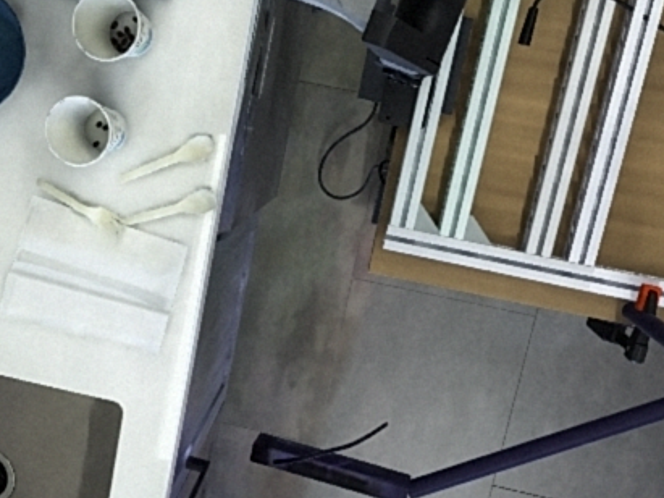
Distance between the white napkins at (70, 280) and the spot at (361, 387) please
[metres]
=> 1.06
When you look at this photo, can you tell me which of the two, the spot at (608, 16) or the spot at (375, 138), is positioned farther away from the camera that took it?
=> spot at (375, 138)
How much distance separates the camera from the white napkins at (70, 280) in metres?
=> 1.09
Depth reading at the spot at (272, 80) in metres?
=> 1.35
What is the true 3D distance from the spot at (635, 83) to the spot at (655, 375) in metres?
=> 1.08
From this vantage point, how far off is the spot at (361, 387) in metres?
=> 2.00
